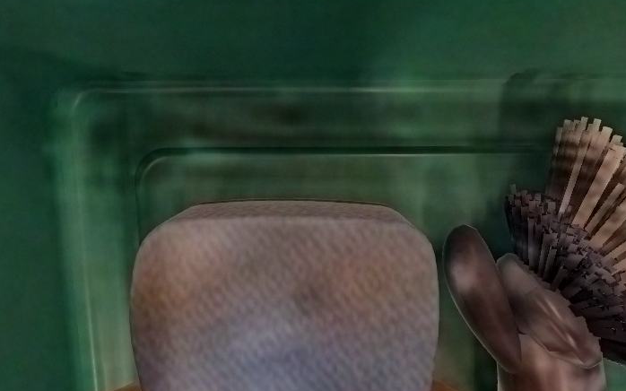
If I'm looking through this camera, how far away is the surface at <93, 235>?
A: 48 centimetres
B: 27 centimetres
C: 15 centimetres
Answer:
C: 15 centimetres
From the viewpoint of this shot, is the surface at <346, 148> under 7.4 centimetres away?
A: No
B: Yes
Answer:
A: No
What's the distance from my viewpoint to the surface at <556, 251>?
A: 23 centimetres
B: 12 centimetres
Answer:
B: 12 centimetres
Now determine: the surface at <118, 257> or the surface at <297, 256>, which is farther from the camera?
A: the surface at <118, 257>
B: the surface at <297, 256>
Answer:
A: the surface at <118, 257>
